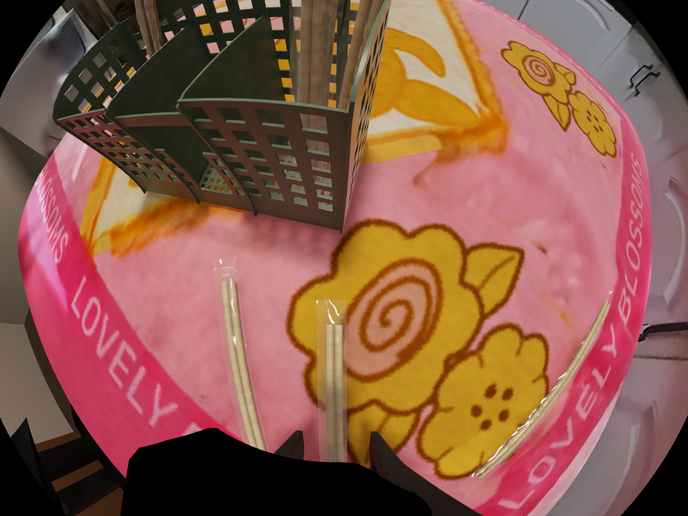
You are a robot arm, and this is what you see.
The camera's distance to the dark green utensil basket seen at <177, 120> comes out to 8.0 cm.
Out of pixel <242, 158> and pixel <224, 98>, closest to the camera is pixel <224, 98>.
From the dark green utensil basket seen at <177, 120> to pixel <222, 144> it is 2.3 cm.
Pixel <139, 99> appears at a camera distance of 8.6 cm.
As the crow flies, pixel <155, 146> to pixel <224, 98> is 8.4 cm.
